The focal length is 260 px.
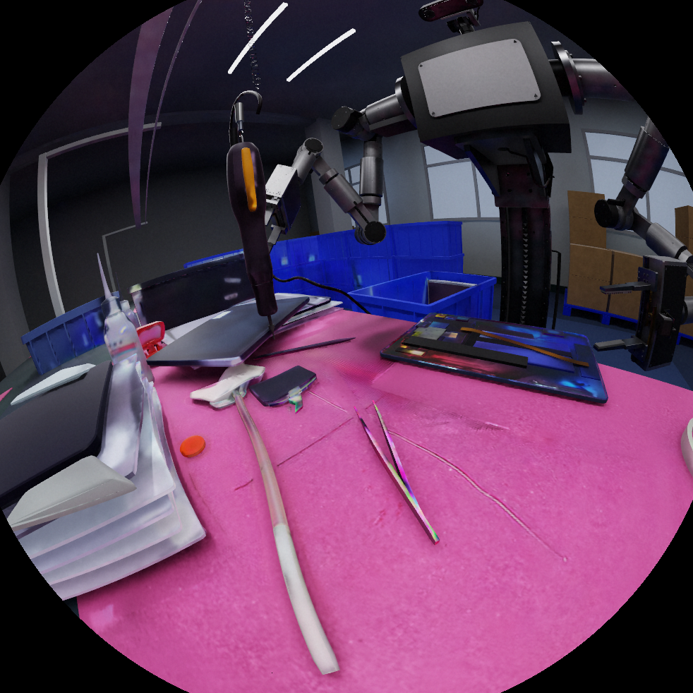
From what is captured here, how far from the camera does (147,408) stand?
0.140 m

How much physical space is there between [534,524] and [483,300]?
1139 mm

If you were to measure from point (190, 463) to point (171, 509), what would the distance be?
9.6 centimetres

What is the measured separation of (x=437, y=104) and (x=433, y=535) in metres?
0.591

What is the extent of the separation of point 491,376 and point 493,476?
0.108m

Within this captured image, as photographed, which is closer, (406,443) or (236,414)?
(406,443)

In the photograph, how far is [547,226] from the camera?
45.5 cm

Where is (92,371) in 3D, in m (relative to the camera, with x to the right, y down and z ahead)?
(-0.240, 0.024, 0.165)

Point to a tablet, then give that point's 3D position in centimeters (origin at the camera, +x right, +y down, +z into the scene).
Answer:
(579,376), at (22.5, 2.9, 18.2)

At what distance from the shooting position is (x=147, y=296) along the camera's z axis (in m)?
0.428

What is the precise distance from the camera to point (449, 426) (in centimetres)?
17.6

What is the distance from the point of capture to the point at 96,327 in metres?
0.577

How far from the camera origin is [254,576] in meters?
0.088

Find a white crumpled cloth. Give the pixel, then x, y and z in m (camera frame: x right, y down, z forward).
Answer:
(245,380), at (-0.104, 0.034, 0.254)

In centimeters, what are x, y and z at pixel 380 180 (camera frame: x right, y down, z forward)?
(9.1, -45.0, 60.9)

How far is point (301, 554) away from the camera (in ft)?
0.334

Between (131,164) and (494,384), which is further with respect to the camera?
(131,164)

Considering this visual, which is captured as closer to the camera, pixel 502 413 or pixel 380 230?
pixel 502 413

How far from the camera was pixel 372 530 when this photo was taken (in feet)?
0.368

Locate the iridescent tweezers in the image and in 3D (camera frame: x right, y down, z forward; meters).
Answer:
[413, 505], at (0.035, 0.082, 0.116)
